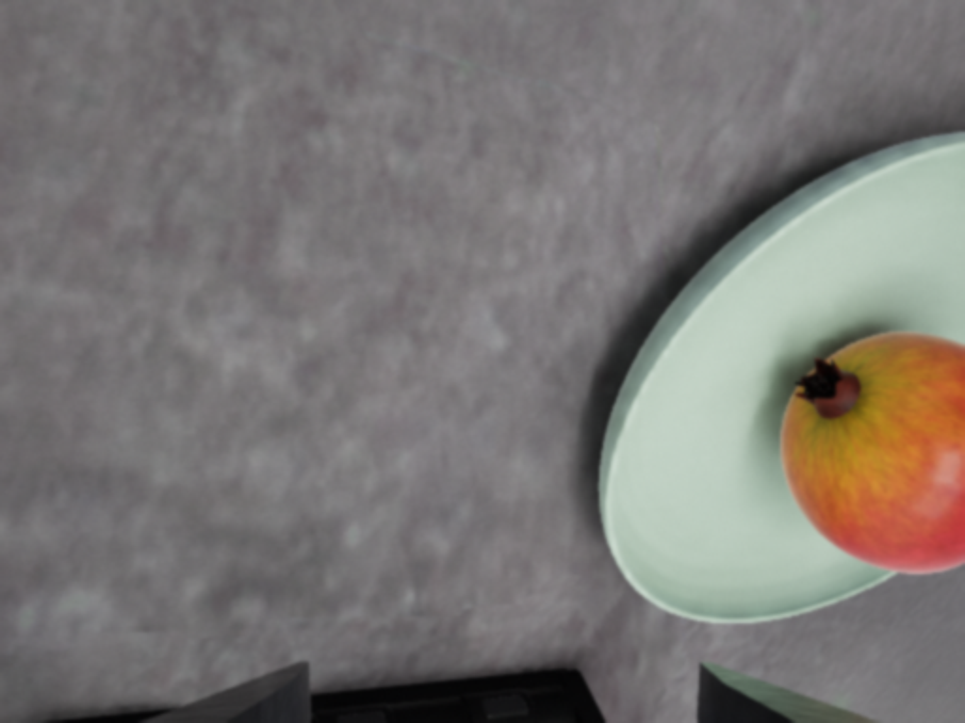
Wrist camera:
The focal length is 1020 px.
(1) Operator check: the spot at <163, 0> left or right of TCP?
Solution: left
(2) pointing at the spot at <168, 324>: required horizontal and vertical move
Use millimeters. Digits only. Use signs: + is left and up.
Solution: 85, 33
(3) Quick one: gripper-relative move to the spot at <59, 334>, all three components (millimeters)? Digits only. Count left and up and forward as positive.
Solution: 110, 33, 107
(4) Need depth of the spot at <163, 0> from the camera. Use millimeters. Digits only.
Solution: 219
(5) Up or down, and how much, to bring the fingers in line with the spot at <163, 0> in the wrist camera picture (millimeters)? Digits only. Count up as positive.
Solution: 110
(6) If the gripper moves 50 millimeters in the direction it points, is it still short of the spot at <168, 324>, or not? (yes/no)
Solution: yes
